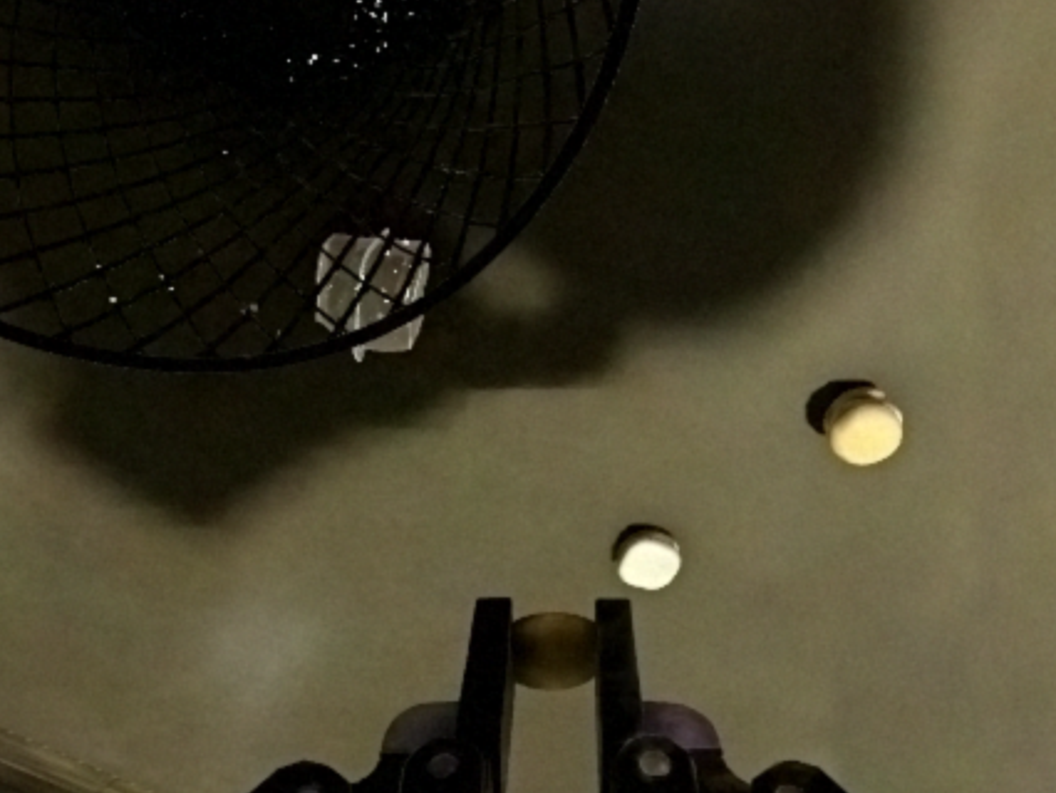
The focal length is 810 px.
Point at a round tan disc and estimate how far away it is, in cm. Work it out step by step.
Pixel: (861, 429)
Edge pixels: (840, 458), (889, 409)
Apparent size = sqrt((889 - 840)^2 + (458 - 409)^2) = 69 px
Real size: about 2.3 cm
Depth = focal length * real size / apparent size = 810 * 2.3 / 69 = 27.0 cm
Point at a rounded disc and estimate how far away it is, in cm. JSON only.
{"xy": [541, 635], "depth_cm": 15.2}
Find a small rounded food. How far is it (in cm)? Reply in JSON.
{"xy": [663, 566], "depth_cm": 31.9}
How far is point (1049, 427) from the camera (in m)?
0.303
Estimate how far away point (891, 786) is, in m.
0.433
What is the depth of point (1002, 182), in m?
0.251
